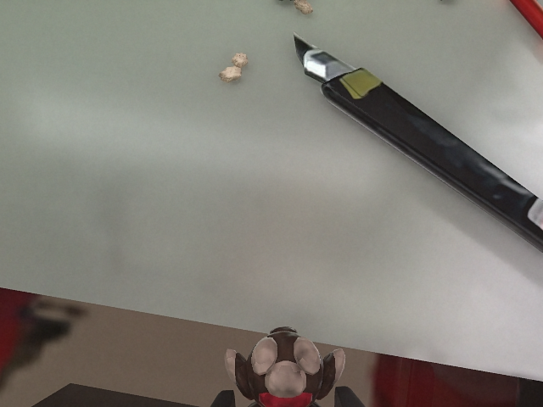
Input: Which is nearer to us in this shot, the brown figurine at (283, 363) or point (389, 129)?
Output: It's the brown figurine at (283, 363).
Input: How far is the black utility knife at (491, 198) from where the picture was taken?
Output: 17 cm from the camera.
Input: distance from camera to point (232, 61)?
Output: Depth: 19 cm.
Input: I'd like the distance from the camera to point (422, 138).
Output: Estimated at 18 cm.
